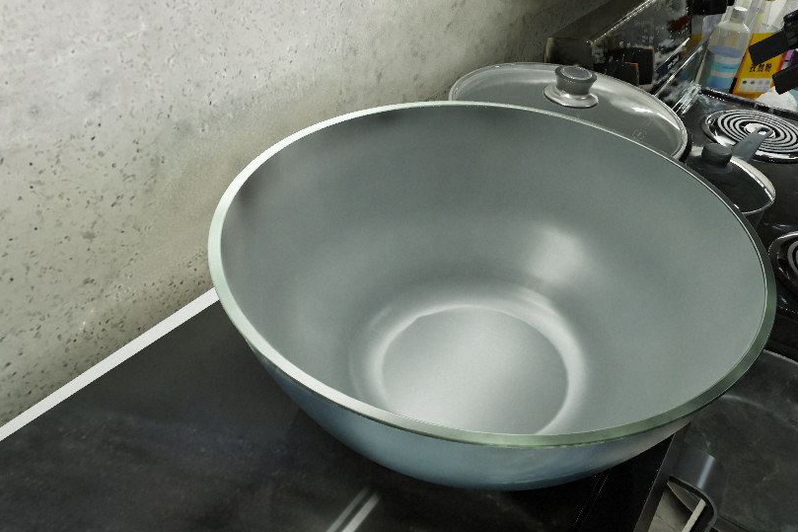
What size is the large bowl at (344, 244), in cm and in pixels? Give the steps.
True span ≈ 27.7 cm
Edges: (208, 261), (771, 332)
Span in the image = √((771 - 208)² + (332 - 261)²) = 567 px
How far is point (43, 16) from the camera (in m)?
0.333
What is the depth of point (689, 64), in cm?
132.2
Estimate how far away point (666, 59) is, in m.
1.067
